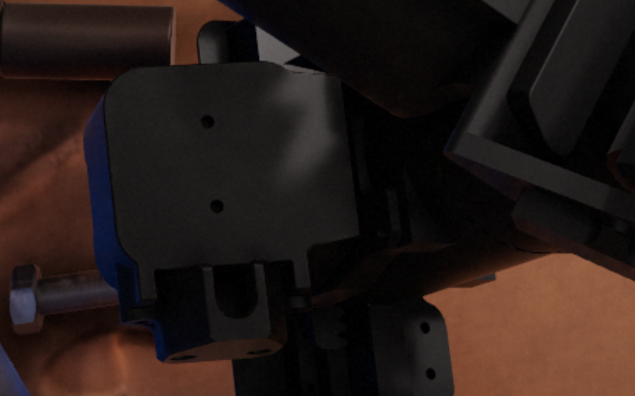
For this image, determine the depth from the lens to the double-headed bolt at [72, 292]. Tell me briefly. Depth: 0.676 m.
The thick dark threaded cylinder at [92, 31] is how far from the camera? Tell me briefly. Somewhere near 0.682 m.
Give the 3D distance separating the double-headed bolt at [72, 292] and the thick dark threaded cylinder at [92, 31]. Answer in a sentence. It comes to 0.077 m.
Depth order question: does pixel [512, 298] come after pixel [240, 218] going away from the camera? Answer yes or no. yes
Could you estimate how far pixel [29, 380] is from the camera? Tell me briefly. 0.686 m from the camera.
